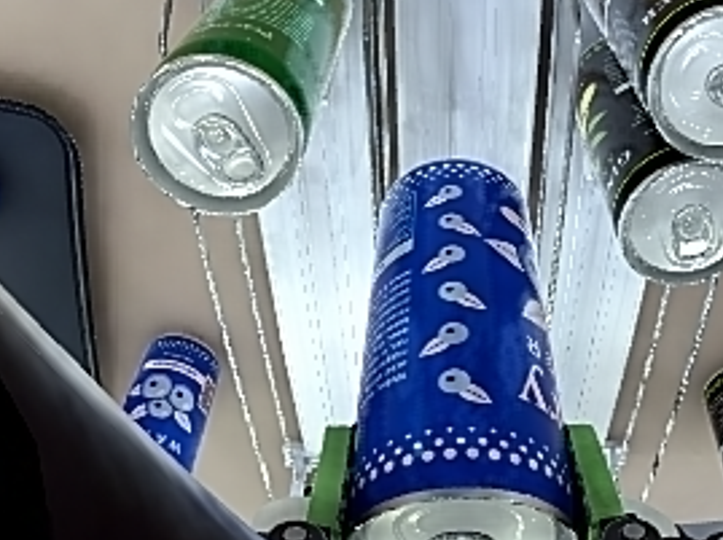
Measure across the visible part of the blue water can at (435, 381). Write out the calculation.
Actual size ≈ 4.8 cm
Edge pixels: (360, 381), (555, 381)
Size in pixels = 555 - 360 = 195 px
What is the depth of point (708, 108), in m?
0.205
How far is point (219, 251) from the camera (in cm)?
39.8
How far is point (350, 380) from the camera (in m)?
0.445
